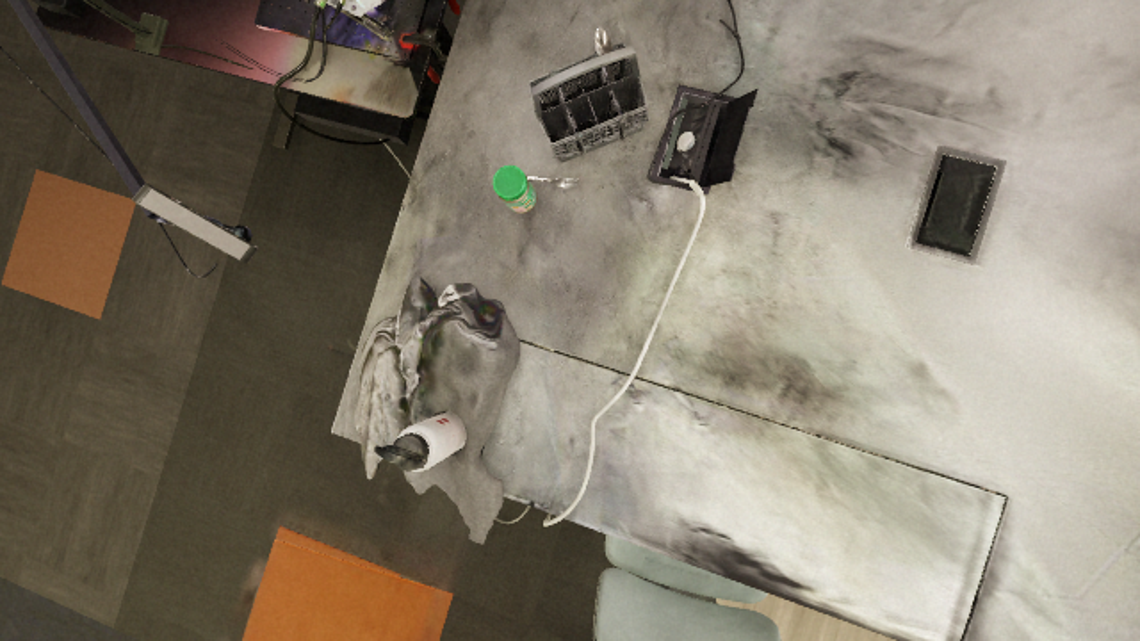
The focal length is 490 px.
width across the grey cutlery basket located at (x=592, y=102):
9.0 in.
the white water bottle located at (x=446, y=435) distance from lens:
39.3 in.
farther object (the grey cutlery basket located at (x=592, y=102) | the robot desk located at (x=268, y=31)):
The robot desk.
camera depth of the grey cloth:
43.0 in.
